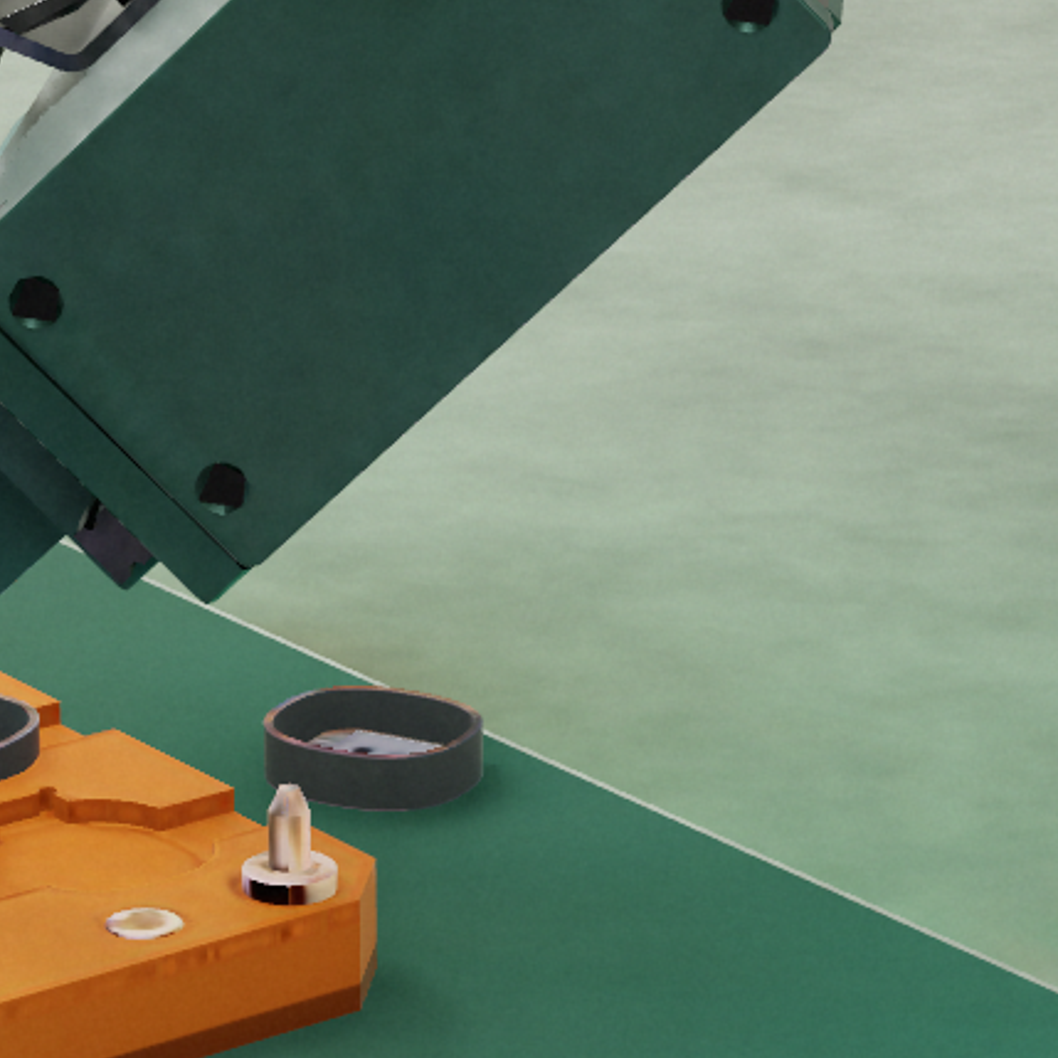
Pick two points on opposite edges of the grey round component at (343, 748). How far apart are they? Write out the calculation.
Real size ≈ 2.9 cm
Edge pixels: (264, 748), (482, 748)
Apparent size = 482 − 264 = 218 px
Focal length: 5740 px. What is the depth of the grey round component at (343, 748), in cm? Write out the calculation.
Depth = focal length × real size / apparent size = 5740 × 2.9 / 218 = 76.4 cm
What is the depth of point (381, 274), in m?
0.570
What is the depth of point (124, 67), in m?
0.596
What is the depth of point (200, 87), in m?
0.566
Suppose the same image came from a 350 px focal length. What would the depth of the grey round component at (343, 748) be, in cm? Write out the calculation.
Depth = focal length × real size / apparent size = 350 × 2.9 / 218 = 4.7 cm
